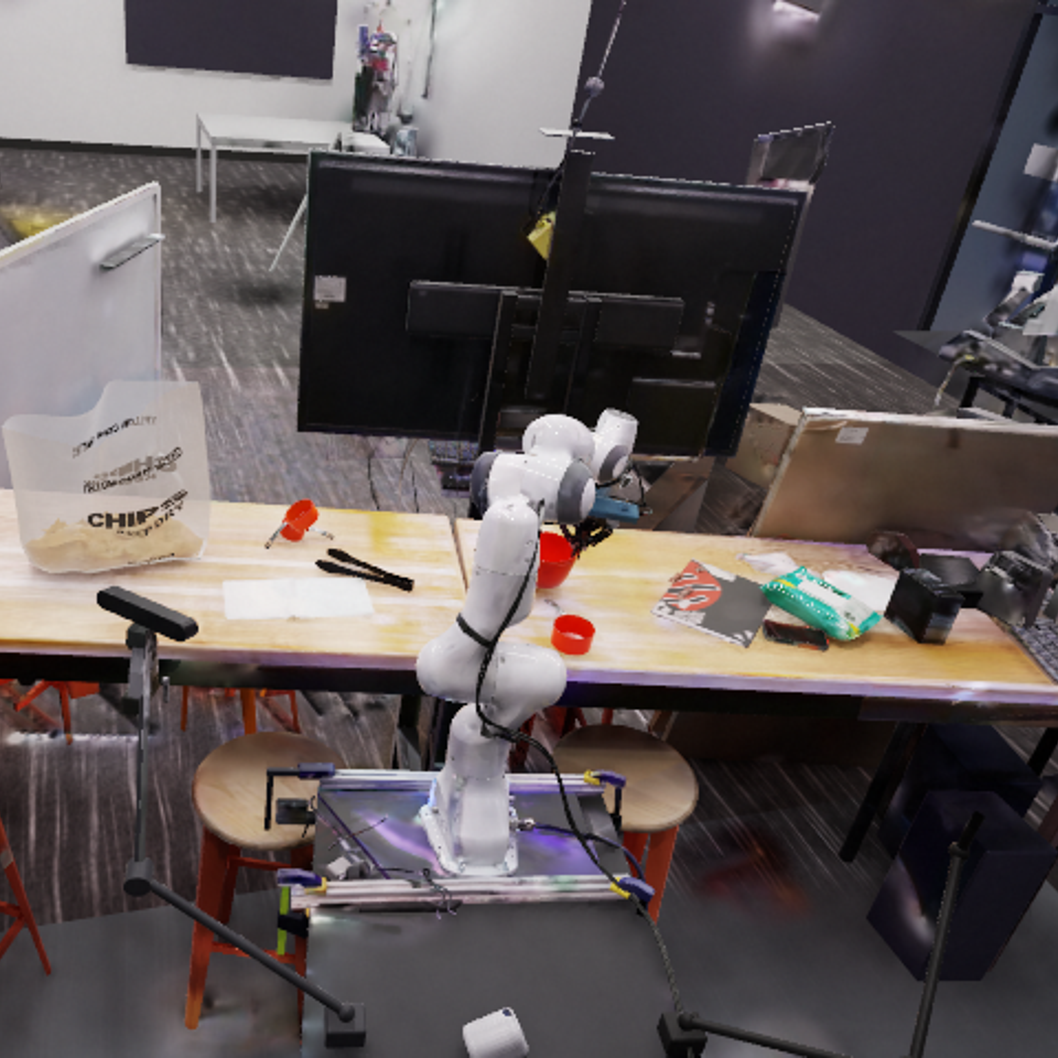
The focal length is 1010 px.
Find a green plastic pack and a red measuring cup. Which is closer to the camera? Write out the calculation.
Green plastic pack: pixel (821, 602), depth ≈ 230.0 cm
Red measuring cup: pixel (576, 640), depth ≈ 208.8 cm
Depths: 208.8 < 230.0
Closer to the camera: red measuring cup
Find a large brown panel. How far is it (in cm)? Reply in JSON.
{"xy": [829, 466], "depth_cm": 251.7}
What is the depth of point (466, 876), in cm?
176.9
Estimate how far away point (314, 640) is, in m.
2.061
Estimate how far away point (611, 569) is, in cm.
243.4
